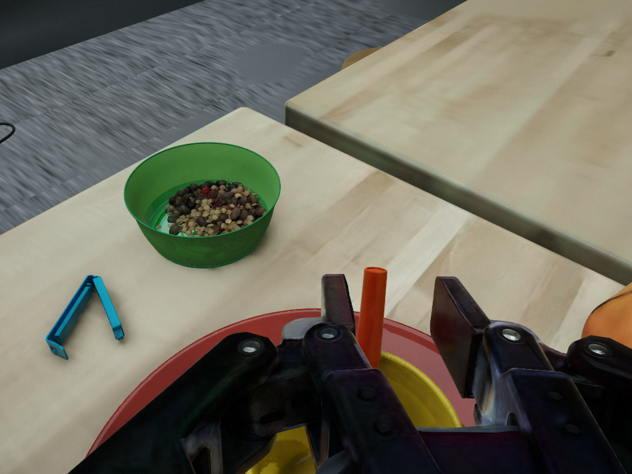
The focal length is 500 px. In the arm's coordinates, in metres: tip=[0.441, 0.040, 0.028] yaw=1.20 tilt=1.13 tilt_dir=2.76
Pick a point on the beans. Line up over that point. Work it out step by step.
Beans: at (187, 205)
Going straight down, the gripper lands at: (360, 404)
Offset right in the image ≈ -0.119 m
Offset up in the image ≈ 0.223 m
Image right, in the arm's axes = (cos(yaw), sin(yaw)) = (cos(1.20), sin(1.20)) = (0.362, 0.932)
Image up, in the arm's axes = (-sin(yaw), cos(yaw)) = (-0.932, 0.362)
Move = offset right × image right + offset up × image up = -0.119 × (0.362, 0.932) + 0.223 × (-0.932, 0.362) = (-0.251, -0.030) m
Target = tip + move = (0.441, 0.040) + (-0.251, -0.030) = (0.190, 0.010) m
Distance to move = √((-0.251)² + (-0.030)²) = 0.253 m
Lined up already (within 0.02 m)? 0.253 ≥ 0.02, so no
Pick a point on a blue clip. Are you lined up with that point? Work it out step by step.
Blue clip: at (78, 307)
Going straight down, the gripper lands at: (360, 404)
Offset right in the image ≈ -0.176 m
Offset up in the image ≈ 0.114 m
Image right, in the arm's axes = (cos(yaw), sin(yaw)) = (cos(1.20), sin(1.20)) = (0.362, 0.932)
Image up, in the arm's axes = (-sin(yaw), cos(yaw)) = (-0.932, 0.362)
Move = offset right × image right + offset up × image up = -0.176 × (0.362, 0.932) + 0.114 × (-0.932, 0.362) = (-0.170, -0.123) m
Target = tip + move = (0.441, 0.040) + (-0.170, -0.123) = (0.271, -0.083) m
Distance to move = √((-0.170)² + (-0.123)²) = 0.210 m
Lined up (within 0.02 m)? 0.210 ≥ 0.02, so no
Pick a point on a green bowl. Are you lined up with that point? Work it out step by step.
Green bowl: at (189, 161)
Going straight down, the gripper lands at: (360, 404)
Offset right in the image ≈ -0.120 m
Offset up in the image ≈ 0.257 m
Image right, in the arm's axes = (cos(yaw), sin(yaw)) = (cos(1.20), sin(1.20)) = (0.362, 0.932)
Image up, in the arm's axes = (-sin(yaw), cos(yaw)) = (-0.932, 0.362)
Move = offset right × image right + offset up × image up = -0.120 × (0.362, 0.932) + 0.257 × (-0.932, 0.362) = (-0.283, -0.019) m
Target = tip + move = (0.441, 0.040) + (-0.283, -0.019) = (0.158, 0.021) m
Distance to move = √((-0.283)² + (-0.019)²) = 0.284 m
Lined up (within 0.02 m)? 0.284 ≥ 0.02, so no
